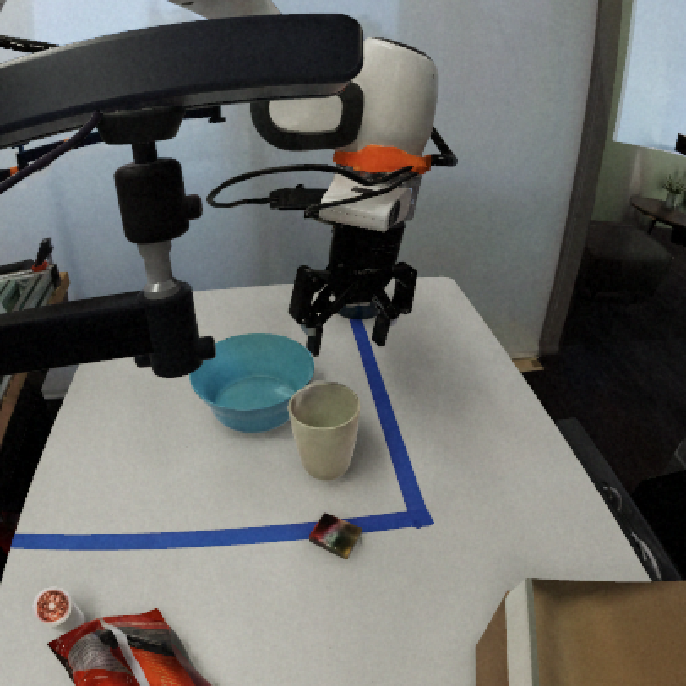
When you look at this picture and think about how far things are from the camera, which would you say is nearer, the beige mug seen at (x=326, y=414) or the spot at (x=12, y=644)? Depth-wise, of the beige mug seen at (x=326, y=414) and the spot at (x=12, y=644), the nearer is the spot at (x=12, y=644).
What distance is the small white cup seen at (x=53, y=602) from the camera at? The depth of the small white cup seen at (x=53, y=602) is 37.6 cm.
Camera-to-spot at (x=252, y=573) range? Relative to the camera, the spot at (x=252, y=573) sits at a depth of 47.3 cm.
